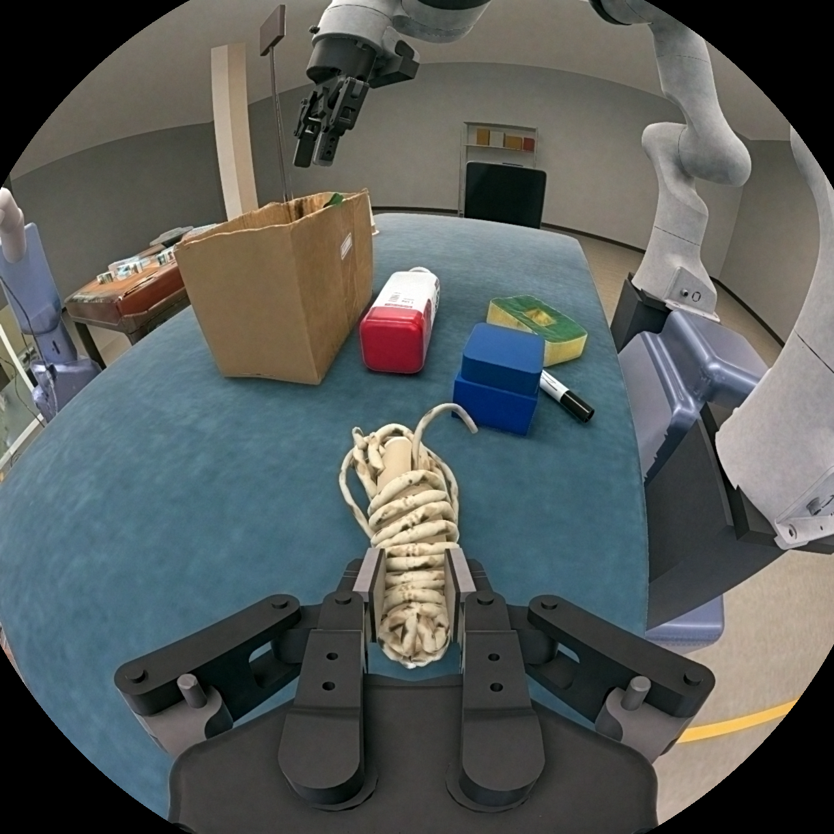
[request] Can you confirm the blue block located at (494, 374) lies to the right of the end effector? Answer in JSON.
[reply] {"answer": true}
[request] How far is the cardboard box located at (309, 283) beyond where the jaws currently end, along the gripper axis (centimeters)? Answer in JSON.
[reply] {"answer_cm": 13.5}
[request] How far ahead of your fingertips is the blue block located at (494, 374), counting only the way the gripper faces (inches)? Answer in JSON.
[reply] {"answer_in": 4.4}
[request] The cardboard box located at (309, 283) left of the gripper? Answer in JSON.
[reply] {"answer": true}
